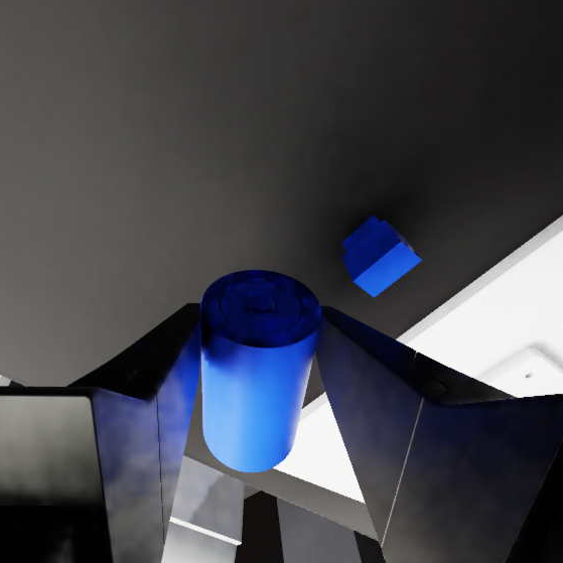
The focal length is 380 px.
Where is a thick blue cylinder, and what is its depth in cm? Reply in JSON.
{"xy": [247, 335], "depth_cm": 9.4}
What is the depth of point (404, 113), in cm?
12.8
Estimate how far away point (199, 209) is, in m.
0.147
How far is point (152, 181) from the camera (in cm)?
14.0
